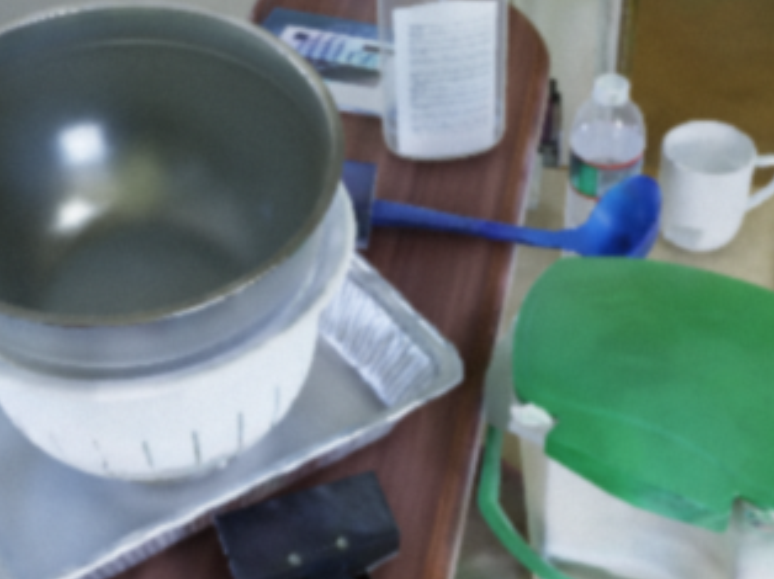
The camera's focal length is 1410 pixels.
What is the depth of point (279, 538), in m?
0.820
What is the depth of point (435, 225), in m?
1.068
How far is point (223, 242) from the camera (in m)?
0.922
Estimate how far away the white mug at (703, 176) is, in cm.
129.6
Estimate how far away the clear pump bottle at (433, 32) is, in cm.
108.0
